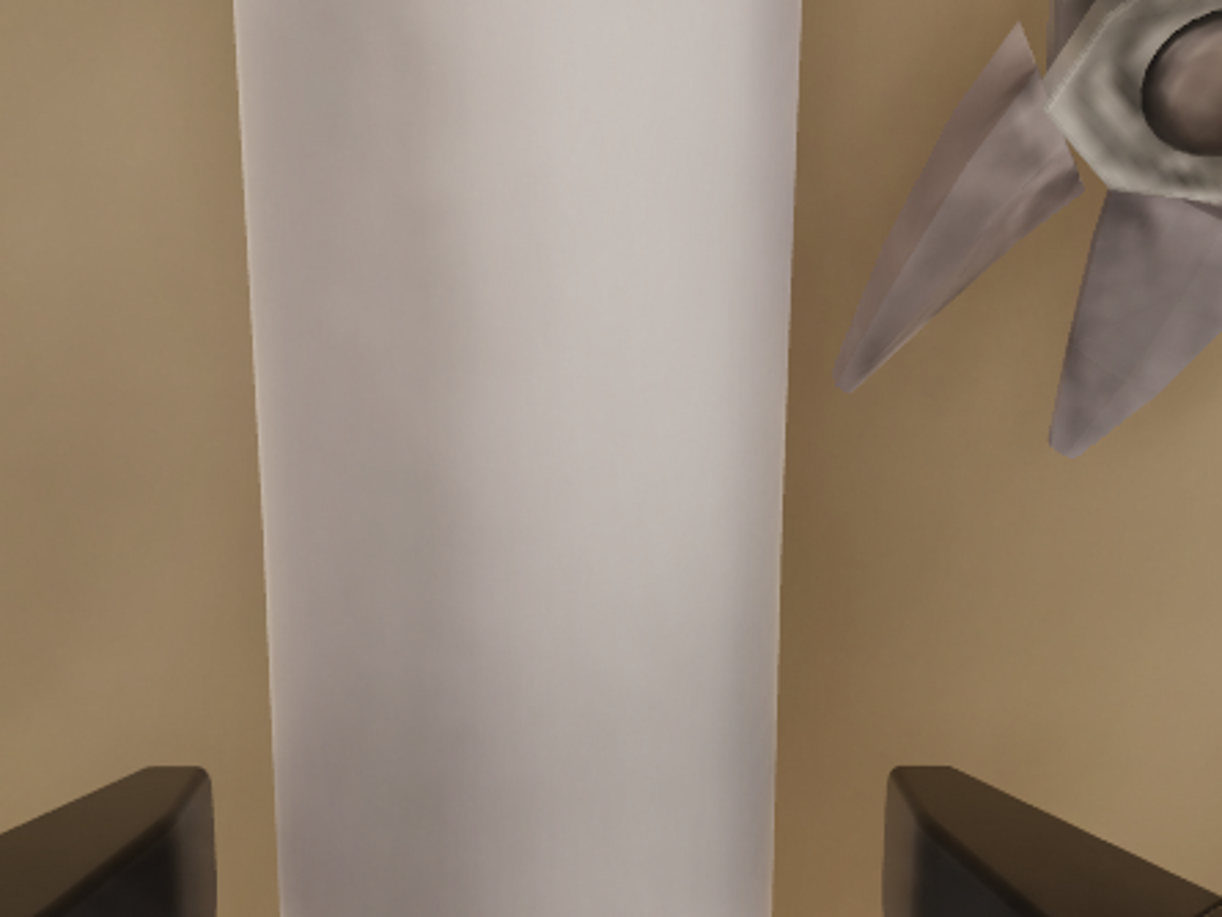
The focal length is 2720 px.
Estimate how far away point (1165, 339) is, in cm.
16.0
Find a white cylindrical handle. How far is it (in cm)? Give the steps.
Pixel: (495, 704)
Edges: (249, 312), (790, 312)
Size in pixels = 790 - 249 = 541 px
Real size ≈ 2.9 cm
Distance = focal length × real size / size in pixels = 2720 × 2.9 / 541 = 14.6 cm
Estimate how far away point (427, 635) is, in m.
0.144
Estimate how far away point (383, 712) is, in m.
0.148
